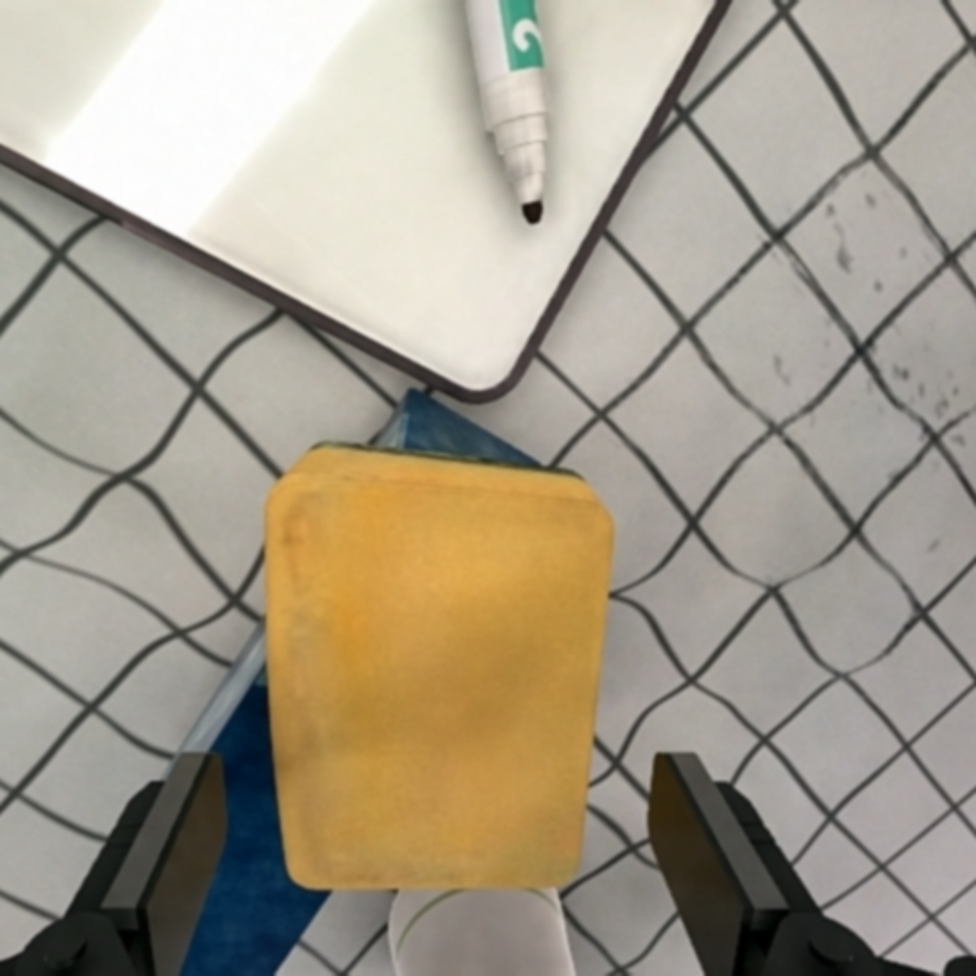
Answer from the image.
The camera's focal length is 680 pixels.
The marker is located 17 cm from the end effector's fingertips.
Centering the tool tip on the surface at x=226, y=970 calls for a sideways translation of 6 cm left.
Relative to where the jaws point in the wrist view, the surface at x=432, y=110 is 14 cm up.
Along where the gripper points, the separation between its tips and the surface at x=432, y=110 is 8 cm.
The forward distance from the fingertips along the approach axis to the surface at x=226, y=970 is 4 cm.
